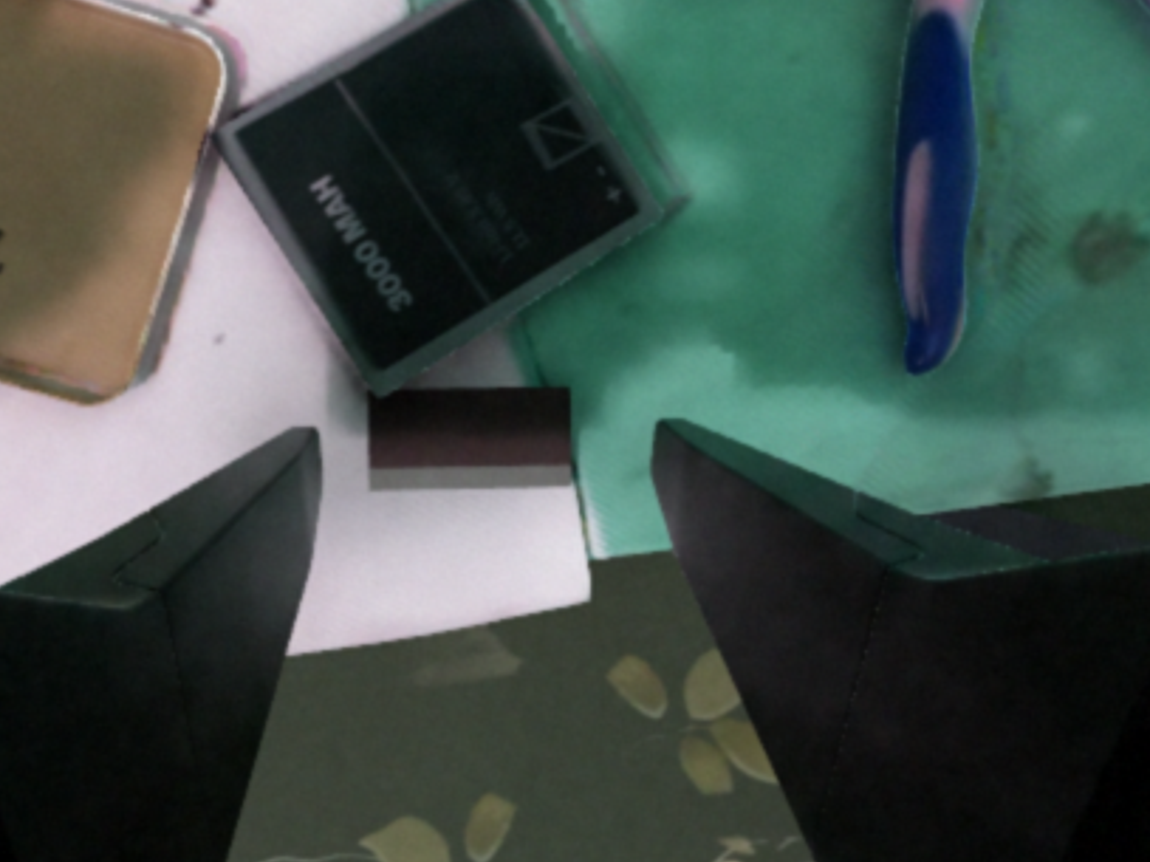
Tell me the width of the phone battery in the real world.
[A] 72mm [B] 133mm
[A]
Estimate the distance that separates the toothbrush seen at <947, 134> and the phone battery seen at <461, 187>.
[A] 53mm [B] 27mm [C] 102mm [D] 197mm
[C]
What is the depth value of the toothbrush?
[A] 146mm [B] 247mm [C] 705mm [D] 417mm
[A]
